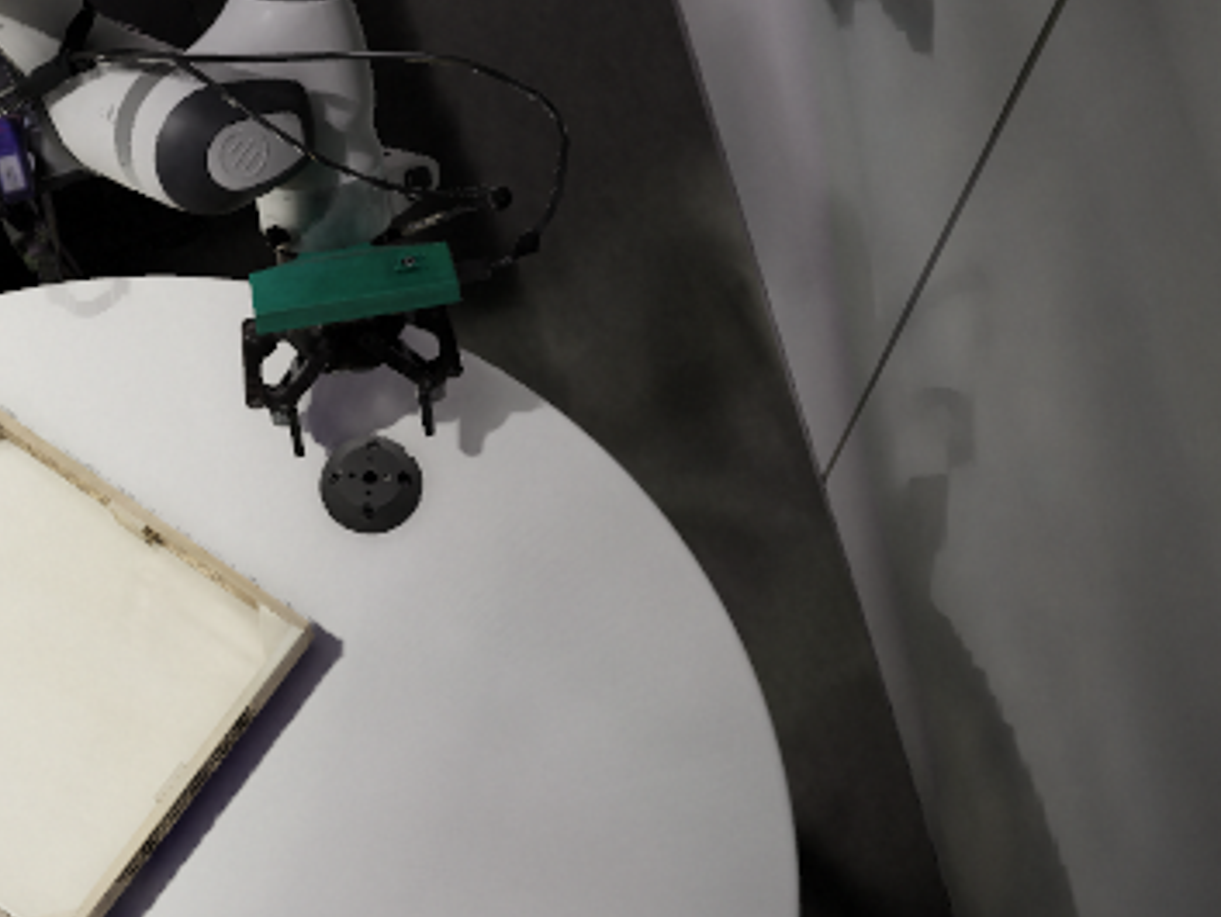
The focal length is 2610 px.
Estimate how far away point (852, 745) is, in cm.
298.3
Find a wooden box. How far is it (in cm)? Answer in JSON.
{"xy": [5, 769], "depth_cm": 180.8}
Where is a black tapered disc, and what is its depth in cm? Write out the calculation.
Pixel: (347, 513)
Opposite edges: (319, 484), (421, 484)
Size in pixels = 421 − 319 = 102 px
Real size ≈ 7.3 cm
Depth = focal length × real size ÷ size in pixels = 2610 × 7.3 ÷ 102 = 186.8 cm
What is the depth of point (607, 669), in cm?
188.9
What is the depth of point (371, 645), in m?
1.87
